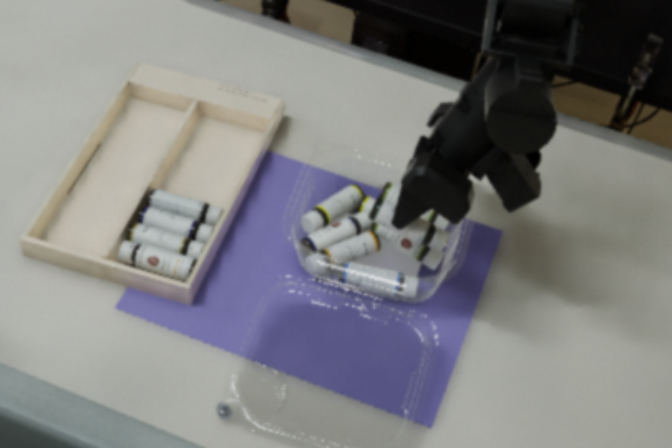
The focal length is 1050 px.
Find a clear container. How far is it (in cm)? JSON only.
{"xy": [357, 382], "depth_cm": 95.6}
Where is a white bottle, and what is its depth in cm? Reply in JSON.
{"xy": [422, 236], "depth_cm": 100.0}
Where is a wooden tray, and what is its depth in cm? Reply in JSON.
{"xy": [203, 116], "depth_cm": 119.7}
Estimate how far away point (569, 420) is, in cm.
97.5
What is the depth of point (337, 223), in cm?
107.9
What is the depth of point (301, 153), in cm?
117.9
